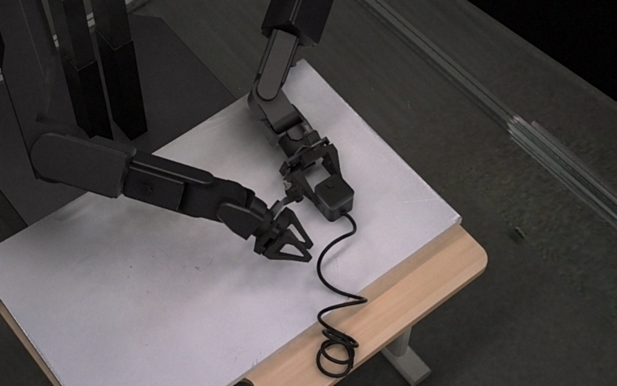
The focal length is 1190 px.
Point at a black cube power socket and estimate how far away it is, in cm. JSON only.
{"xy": [337, 194], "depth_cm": 227.1}
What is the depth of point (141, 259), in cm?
225.4
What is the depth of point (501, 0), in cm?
334.5
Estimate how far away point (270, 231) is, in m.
2.117
